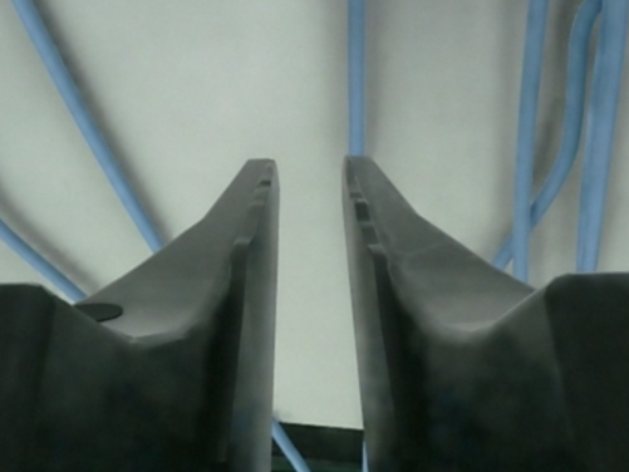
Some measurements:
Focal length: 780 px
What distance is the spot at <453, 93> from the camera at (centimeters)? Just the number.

19.1

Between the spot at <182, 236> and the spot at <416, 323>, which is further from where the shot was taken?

spot at <182, 236>

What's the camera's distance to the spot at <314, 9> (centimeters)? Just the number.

18.1

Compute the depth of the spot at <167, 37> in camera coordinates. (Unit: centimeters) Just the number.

18.9

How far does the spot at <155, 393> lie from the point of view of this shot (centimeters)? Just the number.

5.5

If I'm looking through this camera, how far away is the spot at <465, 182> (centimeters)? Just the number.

20.7

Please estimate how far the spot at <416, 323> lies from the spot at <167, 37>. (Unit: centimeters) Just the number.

13.7

